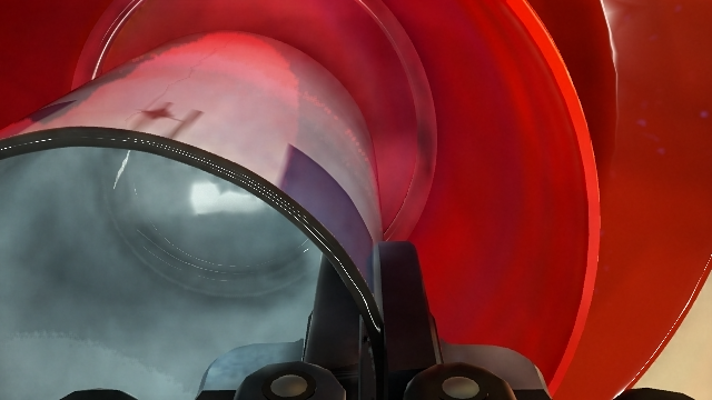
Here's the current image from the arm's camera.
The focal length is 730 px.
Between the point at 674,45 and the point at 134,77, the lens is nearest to the point at 134,77.
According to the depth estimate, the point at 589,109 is 0.193 metres from the camera.
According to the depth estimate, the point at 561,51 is 0.192 metres from the camera.
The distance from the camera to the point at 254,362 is 0.091 metres.
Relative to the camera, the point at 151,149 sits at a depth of 0.085 metres.
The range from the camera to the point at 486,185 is 0.172 metres.
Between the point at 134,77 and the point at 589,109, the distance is 0.124 metres.
